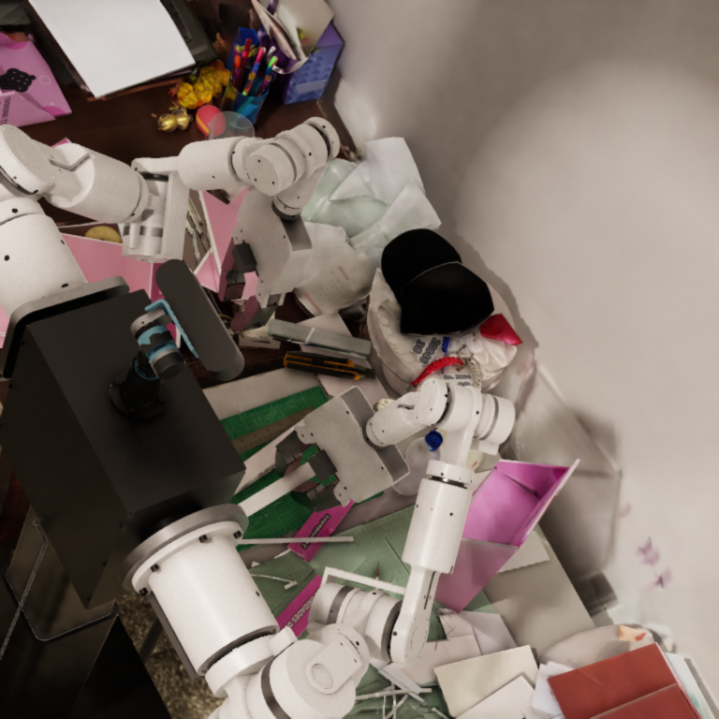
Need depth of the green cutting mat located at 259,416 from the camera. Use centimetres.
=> 288cm
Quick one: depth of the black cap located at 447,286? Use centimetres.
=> 281cm
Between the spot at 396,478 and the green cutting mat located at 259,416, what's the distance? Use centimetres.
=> 43cm
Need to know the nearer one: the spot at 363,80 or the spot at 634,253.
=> the spot at 634,253
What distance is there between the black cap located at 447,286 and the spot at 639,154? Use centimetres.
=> 39cm
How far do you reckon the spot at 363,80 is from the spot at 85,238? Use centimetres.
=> 64cm
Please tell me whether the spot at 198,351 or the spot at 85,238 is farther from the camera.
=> the spot at 85,238
